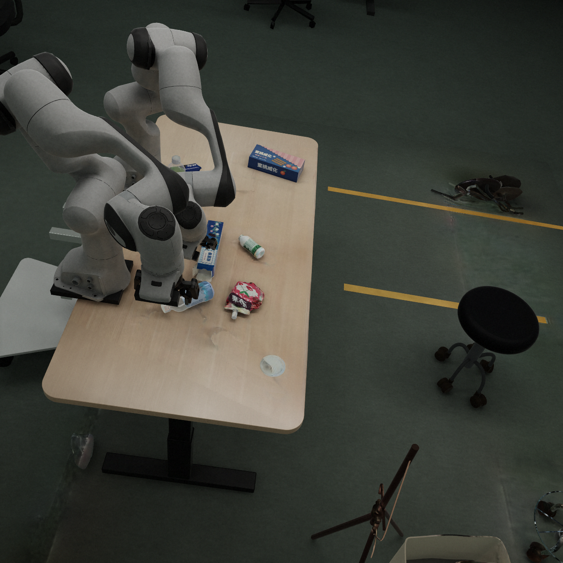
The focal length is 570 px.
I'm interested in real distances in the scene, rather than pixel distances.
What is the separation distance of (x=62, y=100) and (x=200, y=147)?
3.909 ft

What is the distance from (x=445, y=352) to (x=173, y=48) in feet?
5.905

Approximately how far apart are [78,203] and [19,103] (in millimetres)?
331

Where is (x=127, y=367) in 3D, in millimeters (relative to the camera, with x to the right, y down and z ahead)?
(-426, 237, 1566)

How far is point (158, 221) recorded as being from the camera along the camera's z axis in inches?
41.68

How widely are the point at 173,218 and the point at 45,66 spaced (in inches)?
18.68

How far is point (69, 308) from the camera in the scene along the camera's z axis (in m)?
2.311

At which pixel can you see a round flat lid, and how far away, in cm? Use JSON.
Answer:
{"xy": [269, 369], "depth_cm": 162.4}

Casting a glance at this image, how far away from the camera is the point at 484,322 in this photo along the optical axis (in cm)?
218.1

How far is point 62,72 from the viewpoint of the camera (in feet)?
4.022

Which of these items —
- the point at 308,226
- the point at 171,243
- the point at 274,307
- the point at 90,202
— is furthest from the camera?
the point at 308,226

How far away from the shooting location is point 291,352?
1.677 meters

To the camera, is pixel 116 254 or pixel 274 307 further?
pixel 274 307

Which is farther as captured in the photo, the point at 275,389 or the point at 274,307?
the point at 274,307

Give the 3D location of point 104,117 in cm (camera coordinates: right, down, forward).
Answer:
(-36.6, -33.8, 116.5)

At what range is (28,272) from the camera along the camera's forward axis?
240.9cm

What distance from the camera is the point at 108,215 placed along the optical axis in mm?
1104

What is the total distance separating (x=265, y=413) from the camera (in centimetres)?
152.9
